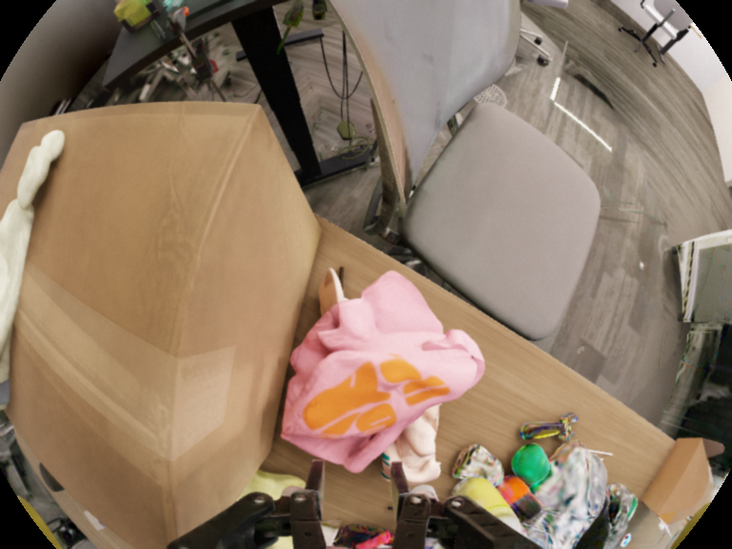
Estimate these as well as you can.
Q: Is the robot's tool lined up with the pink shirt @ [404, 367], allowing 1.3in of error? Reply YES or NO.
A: NO.
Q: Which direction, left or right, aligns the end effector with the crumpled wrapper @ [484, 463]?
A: right
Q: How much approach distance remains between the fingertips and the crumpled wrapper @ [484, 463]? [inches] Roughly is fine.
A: 8in or so.
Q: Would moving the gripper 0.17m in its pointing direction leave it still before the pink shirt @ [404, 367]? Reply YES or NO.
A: NO.
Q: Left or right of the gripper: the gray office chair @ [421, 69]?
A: Right, that's it.
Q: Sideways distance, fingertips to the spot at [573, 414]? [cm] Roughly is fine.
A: My estimate is 34cm to the right.
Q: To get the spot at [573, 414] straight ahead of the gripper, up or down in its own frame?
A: In the gripper's own frame, the vertical direction toward the spot at [573, 414] is down.
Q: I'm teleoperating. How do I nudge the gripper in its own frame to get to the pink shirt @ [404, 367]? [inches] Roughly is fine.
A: Shift 1in to the right, 2in up and 3in forward.
